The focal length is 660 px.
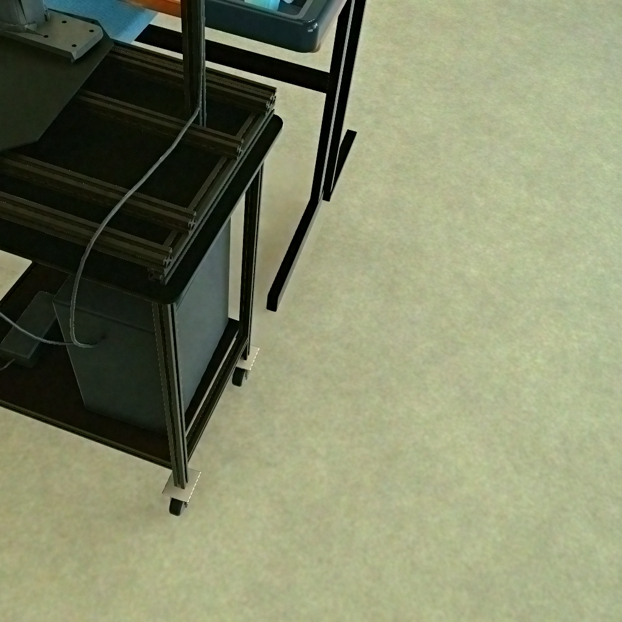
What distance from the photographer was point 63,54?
0.83 m

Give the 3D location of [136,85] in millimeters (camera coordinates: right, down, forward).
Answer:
(-242, -314, 921)

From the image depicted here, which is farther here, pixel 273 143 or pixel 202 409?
pixel 202 409

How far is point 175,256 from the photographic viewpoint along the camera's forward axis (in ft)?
2.35

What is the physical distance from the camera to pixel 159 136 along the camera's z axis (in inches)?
33.90

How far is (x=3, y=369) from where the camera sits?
3.768ft

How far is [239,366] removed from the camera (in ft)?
4.33

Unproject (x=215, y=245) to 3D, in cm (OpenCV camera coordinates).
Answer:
(-14.4, -10.0, 100.0)

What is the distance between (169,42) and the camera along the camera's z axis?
1446 mm

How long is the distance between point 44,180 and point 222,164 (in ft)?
0.68

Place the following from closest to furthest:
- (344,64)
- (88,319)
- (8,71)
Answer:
(8,71) < (88,319) < (344,64)

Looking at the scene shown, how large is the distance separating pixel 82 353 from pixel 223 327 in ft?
1.02

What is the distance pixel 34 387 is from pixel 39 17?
1.960 ft

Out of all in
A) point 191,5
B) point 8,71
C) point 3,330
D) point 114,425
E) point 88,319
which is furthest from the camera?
point 3,330

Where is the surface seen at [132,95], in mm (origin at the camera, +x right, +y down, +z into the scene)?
(-245, -295, 906)

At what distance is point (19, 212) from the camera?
2.297 feet

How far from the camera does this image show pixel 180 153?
2.774 ft

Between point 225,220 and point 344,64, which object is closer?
point 225,220

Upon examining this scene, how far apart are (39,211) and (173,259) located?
0.15 meters

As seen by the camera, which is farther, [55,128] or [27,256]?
[55,128]

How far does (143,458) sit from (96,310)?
0.34 m

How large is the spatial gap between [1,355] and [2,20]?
22.10 inches

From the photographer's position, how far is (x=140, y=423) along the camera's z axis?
109.7 centimetres
